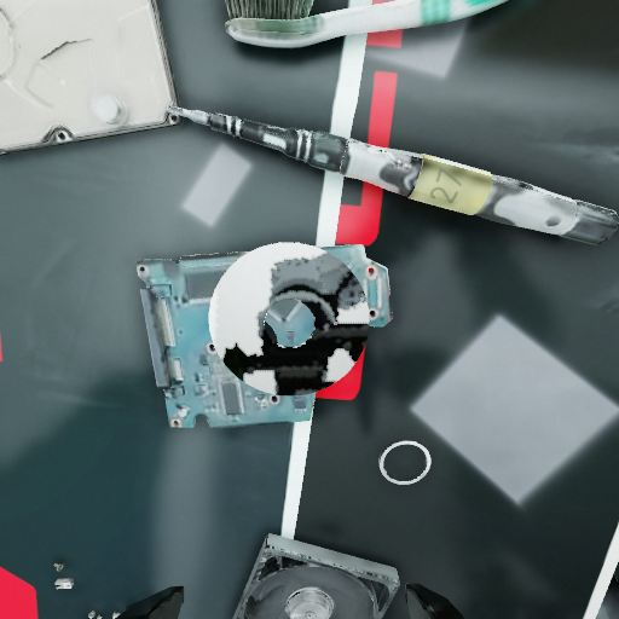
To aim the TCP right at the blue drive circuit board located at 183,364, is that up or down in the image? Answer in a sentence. In my own camera frame, to point at the blue drive circuit board located at 183,364 I have to go up.
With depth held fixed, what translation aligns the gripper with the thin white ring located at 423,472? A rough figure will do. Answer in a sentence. To line the gripper up with the thin white ring located at 423,472, it should move 6 centimeters to the right and 2 centimeters up.
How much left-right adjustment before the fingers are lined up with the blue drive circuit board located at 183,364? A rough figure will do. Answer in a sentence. The lateral offset of the blue drive circuit board located at 183,364 from the gripper fingertips is 5 centimeters to the left.
